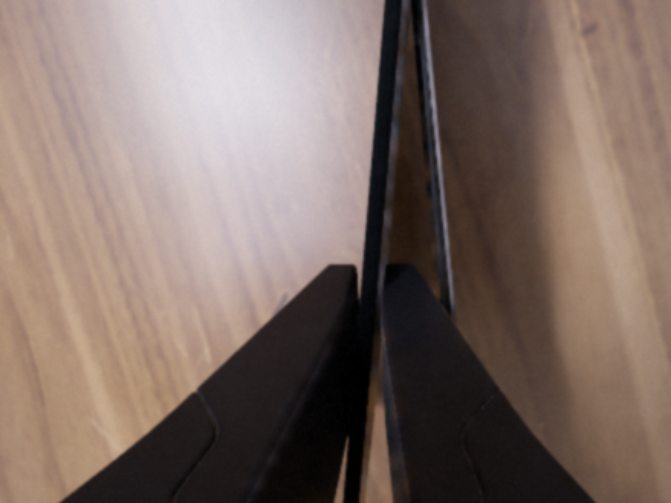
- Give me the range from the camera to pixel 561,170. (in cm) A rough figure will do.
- 20 cm.
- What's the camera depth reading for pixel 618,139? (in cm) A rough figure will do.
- 20 cm.
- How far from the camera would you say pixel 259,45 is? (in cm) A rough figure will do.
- 21 cm.
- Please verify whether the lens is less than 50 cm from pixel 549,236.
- Yep.
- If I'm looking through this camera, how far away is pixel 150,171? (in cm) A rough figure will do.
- 22 cm.
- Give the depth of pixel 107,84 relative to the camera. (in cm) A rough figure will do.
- 22 cm.
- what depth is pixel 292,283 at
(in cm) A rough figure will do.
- 22 cm.
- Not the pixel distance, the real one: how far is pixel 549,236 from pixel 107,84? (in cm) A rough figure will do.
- 15 cm.
